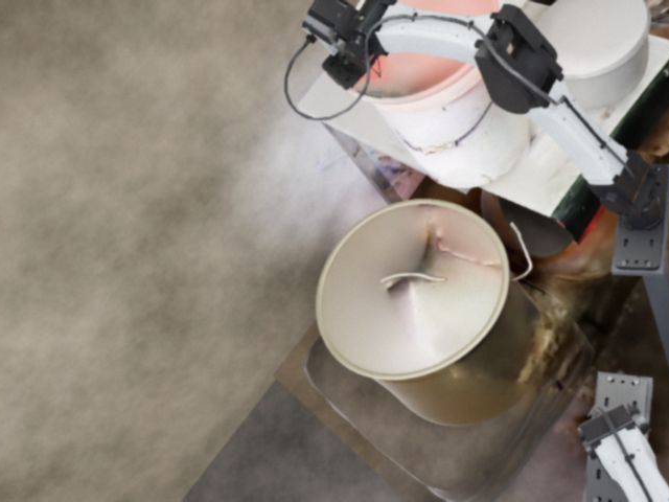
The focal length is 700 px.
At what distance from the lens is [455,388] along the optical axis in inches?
60.26

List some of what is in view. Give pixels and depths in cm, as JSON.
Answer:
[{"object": "lidded stockpot", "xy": [410, 255], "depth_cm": 155.9}, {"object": "white lidded pot", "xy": [613, 92], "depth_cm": 145.6}]

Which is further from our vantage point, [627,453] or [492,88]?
[492,88]

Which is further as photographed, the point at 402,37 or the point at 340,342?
the point at 340,342

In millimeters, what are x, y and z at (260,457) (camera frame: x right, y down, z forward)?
(-253, 709, 2416)

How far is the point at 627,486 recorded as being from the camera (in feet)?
2.722

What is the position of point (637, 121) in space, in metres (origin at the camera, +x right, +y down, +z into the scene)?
(0.650, -0.277, 1.503)

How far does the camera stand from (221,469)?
2.471 metres

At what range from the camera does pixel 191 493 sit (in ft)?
8.147

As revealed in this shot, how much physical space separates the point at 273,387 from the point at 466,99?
1.494 meters

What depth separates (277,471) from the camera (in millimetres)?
2361

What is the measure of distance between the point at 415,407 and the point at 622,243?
2.309 feet

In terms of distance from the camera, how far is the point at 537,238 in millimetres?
1666

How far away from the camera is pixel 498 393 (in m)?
1.624

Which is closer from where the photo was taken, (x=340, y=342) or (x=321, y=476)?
(x=340, y=342)

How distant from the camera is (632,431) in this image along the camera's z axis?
2.960ft

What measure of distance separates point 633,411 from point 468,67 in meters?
0.656

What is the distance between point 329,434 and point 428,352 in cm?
100.1
